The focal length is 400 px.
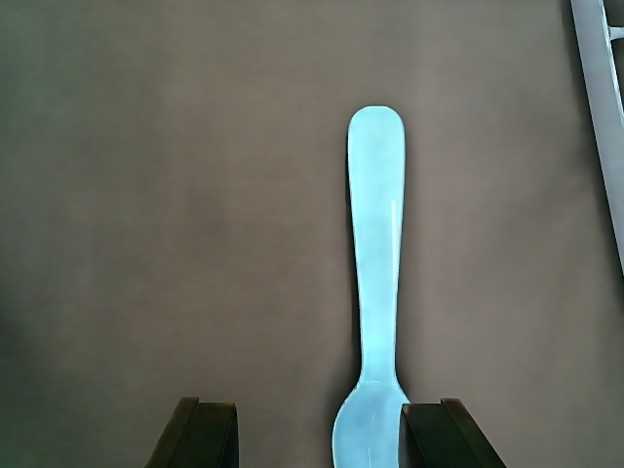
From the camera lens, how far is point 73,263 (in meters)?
0.16

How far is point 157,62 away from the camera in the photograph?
165 mm

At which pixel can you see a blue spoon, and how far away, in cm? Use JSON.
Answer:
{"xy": [378, 422], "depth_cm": 15.6}

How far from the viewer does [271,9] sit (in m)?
0.16

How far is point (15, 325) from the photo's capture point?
16.5 centimetres

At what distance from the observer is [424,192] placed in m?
0.16

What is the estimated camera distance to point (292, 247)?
0.16m

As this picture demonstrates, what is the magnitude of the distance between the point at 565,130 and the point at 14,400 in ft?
0.82

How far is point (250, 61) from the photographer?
16.4 centimetres

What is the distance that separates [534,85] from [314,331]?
0.431 ft

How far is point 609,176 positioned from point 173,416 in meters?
0.17

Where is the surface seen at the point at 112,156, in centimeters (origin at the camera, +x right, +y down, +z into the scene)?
(-8.4, -3.3, 16.5)

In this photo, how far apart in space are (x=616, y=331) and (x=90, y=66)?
238 millimetres

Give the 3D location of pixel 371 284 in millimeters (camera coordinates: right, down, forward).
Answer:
(22, 19, 150)

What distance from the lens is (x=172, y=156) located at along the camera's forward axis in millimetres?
164
